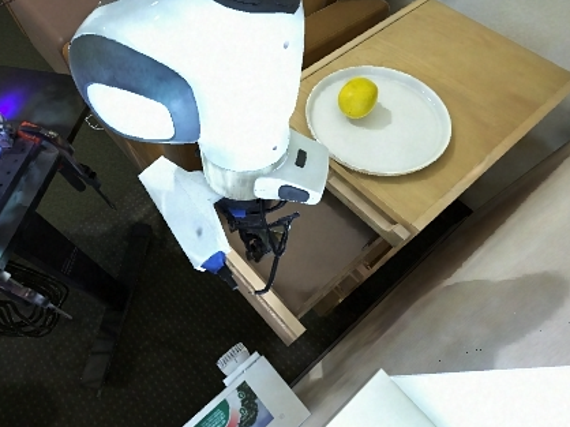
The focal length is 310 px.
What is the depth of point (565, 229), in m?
0.34
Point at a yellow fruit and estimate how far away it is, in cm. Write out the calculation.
Pixel: (357, 104)
Edges: (341, 89), (374, 106)
Span in the image = sqrt((374 - 341)**2 + (106 - 89)**2) = 37 px
Real span ~ 6.8 cm
Depth = focal length * real span / span in the image = 310 * 6.8 / 37 = 57.0 cm
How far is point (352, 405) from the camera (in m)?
0.36
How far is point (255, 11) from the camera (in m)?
0.17
